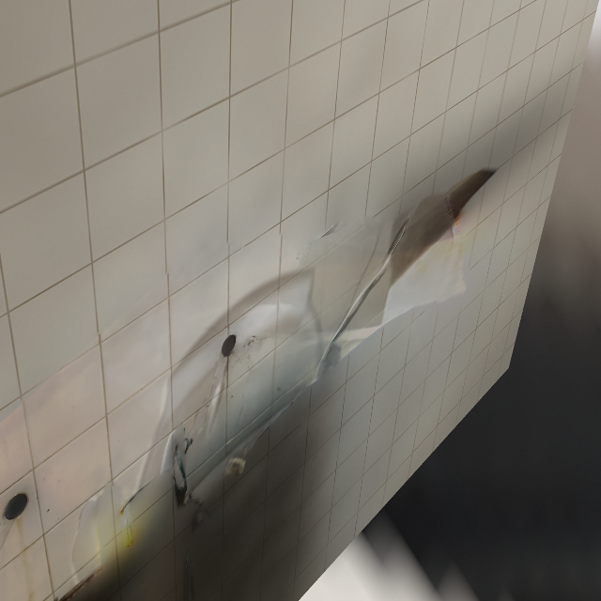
From the camera, how far is the point at (25,500) (m)? Number only.

1.5

distance from camera to the point at (22,494) (m)? Number only.

1.5

What is the depth value of the point at (6,513) (m)? Number only.

1.5

0.64 metres — is the point at (12,516) closer than that to the camera?

No

Am I right that the point at (26,500) is closer to the camera than the point at (230,351), or not?

Yes

